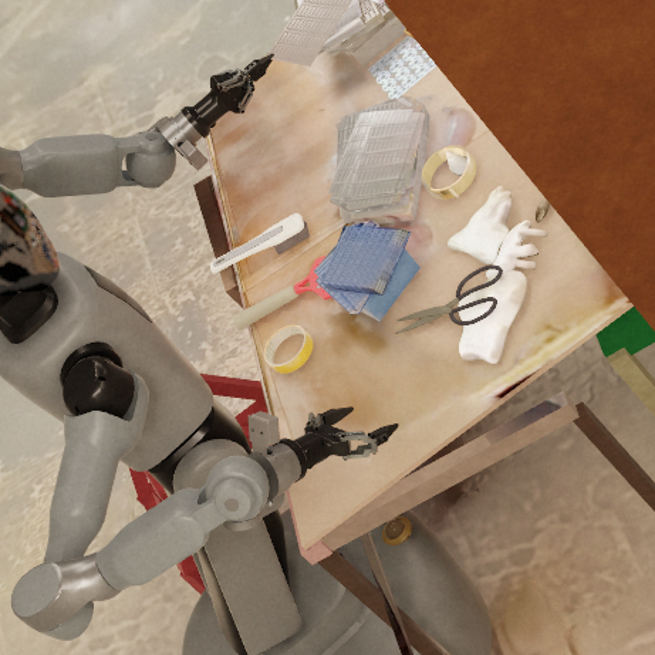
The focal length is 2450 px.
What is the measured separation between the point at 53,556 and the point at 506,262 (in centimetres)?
90.5

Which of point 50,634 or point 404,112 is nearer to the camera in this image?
point 50,634

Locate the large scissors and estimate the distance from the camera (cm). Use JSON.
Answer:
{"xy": [432, 313], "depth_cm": 411.2}

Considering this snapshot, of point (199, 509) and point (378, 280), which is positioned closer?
point (199, 509)

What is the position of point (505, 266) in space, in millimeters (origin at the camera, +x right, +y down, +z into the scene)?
(295, -102, 4073)

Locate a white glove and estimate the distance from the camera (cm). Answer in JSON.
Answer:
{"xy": [515, 247], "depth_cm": 406.9}

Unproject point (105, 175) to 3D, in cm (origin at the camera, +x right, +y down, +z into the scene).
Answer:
(-40.7, -27.9, 449.8)

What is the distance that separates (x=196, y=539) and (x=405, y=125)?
1064mm

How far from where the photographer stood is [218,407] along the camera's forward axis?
4.244 metres

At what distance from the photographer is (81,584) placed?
3.693 meters

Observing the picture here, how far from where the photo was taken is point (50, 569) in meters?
3.709

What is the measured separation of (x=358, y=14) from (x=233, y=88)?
0.267 m

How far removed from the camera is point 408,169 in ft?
14.164

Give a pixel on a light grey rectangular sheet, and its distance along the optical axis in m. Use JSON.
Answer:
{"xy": [320, 6], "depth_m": 4.534}

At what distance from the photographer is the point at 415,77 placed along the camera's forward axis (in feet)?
14.741

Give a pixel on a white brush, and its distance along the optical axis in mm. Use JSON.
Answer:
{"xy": [280, 236], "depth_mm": 4402}

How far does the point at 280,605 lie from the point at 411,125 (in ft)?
2.947

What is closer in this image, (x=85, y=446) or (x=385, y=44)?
(x=85, y=446)

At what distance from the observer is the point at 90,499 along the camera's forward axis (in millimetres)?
3779

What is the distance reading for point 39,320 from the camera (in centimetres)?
392.2

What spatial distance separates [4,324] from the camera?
3.958 meters
